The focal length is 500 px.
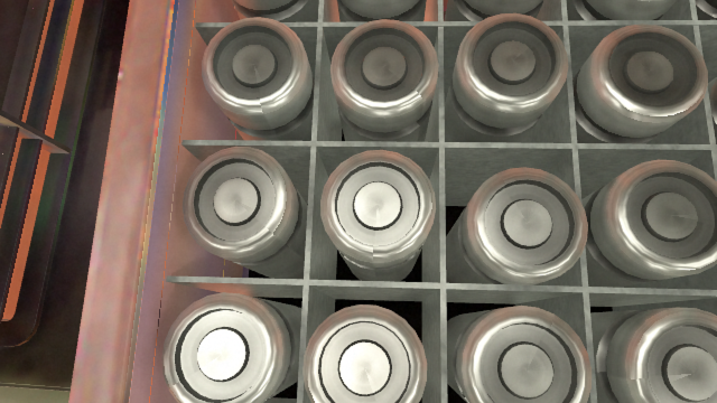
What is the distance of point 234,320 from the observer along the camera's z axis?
0.454 ft

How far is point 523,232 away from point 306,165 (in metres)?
0.077

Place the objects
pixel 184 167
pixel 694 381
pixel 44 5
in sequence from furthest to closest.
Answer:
pixel 44 5, pixel 184 167, pixel 694 381

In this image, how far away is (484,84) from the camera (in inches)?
5.80

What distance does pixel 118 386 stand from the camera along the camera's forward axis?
0.127 metres

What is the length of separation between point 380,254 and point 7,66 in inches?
7.67

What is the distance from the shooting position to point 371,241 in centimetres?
14.1

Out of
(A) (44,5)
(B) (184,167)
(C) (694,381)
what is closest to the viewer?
(C) (694,381)

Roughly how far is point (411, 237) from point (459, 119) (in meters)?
0.053

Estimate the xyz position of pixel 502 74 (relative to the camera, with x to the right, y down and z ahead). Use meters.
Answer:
(0.043, -0.038, 0.149)

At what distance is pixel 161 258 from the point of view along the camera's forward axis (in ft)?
0.482

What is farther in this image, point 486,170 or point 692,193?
point 486,170

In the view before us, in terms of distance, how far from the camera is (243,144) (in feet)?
0.521

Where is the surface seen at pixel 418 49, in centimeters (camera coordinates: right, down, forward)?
(1.8, -4.6, 15.3)

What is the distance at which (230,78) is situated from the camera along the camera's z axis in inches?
6.10

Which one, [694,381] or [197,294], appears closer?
[694,381]

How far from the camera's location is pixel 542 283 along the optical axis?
18.0cm

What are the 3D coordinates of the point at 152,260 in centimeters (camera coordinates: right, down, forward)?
(-5.8, 1.6, 14.1)

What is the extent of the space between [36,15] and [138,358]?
18.2cm

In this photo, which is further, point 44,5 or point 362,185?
point 44,5

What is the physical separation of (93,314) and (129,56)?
0.075 m

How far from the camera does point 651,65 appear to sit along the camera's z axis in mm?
147

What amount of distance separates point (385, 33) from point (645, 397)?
0.402 ft
